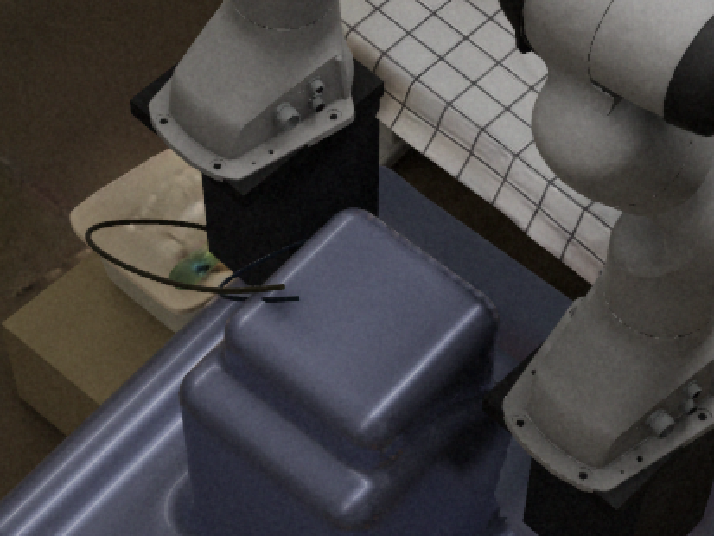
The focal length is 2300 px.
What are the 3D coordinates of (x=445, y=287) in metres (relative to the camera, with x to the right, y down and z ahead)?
(0.087, 0.020, 2.257)

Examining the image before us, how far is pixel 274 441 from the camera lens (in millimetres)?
2252

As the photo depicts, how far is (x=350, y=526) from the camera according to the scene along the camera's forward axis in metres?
2.224

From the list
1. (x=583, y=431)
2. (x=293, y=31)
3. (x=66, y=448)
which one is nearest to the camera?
(x=583, y=431)

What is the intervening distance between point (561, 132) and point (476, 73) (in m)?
0.766

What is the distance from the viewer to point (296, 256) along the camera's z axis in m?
2.283

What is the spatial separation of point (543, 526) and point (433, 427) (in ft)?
0.947

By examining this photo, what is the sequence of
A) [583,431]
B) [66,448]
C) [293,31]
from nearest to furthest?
[583,431] < [293,31] < [66,448]

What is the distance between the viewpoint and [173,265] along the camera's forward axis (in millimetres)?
2778

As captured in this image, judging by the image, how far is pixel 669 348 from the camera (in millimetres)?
2091

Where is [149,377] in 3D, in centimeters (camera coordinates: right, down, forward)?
(-23.6, 12.5, 262.2)

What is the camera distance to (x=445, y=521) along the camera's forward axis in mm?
2434

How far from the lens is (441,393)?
2234mm

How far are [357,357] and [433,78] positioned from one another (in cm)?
36.7

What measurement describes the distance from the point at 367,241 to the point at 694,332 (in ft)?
1.208

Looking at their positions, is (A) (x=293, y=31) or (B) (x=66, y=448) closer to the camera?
(A) (x=293, y=31)

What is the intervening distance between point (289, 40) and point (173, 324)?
0.666 m

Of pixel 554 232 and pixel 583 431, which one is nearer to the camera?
pixel 583 431

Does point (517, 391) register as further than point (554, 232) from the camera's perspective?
No

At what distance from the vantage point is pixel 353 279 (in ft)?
7.421

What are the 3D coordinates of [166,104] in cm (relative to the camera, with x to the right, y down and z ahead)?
(-19.6, -16.9, 238.0)

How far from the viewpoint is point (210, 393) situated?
2281 millimetres

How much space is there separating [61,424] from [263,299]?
0.832 meters
